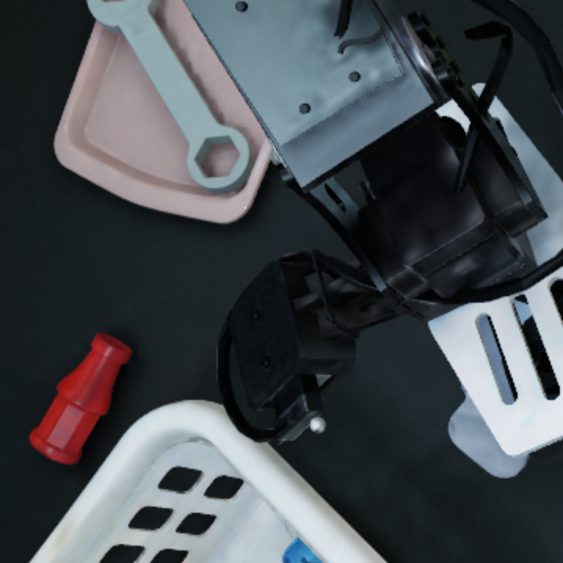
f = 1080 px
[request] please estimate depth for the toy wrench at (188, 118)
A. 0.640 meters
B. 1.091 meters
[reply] A. 0.640 meters
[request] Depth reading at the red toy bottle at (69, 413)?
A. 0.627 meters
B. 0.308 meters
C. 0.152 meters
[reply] A. 0.627 meters
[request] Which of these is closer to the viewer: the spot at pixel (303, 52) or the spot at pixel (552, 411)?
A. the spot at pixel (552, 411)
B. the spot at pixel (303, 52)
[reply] B. the spot at pixel (303, 52)
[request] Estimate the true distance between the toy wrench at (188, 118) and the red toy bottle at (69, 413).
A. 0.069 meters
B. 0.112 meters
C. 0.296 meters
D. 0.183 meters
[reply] D. 0.183 meters
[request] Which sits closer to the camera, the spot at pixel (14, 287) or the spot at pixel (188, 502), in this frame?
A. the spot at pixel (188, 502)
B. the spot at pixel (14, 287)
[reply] A. the spot at pixel (188, 502)
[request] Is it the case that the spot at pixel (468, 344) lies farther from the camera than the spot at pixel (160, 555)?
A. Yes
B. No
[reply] B. No
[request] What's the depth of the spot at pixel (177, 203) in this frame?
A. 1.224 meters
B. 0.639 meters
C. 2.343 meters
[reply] B. 0.639 meters
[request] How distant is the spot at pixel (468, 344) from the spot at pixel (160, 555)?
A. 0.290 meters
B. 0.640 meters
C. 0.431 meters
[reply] A. 0.290 meters
